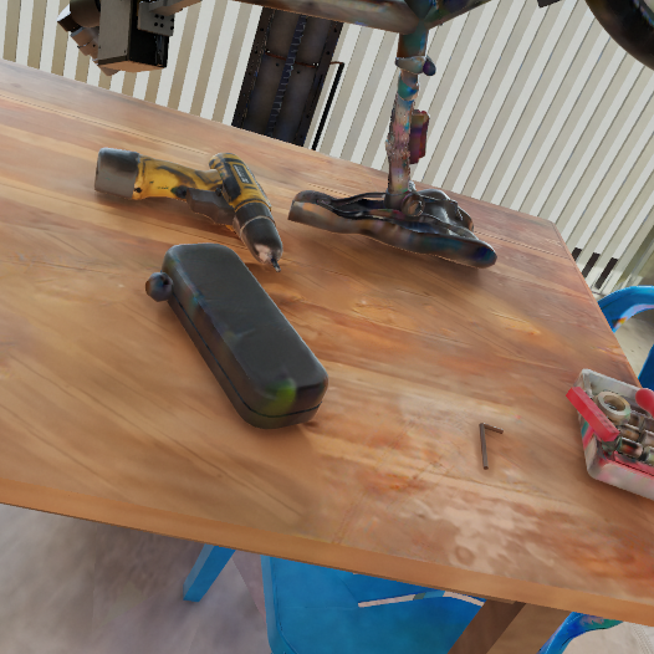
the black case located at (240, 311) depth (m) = 0.715
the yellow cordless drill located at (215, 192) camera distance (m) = 0.888
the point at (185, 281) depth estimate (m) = 0.728
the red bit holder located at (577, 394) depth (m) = 0.801
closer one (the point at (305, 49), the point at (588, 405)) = point at (588, 405)
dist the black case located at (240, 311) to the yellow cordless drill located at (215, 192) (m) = 0.227
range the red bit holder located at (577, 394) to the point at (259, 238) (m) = 0.366
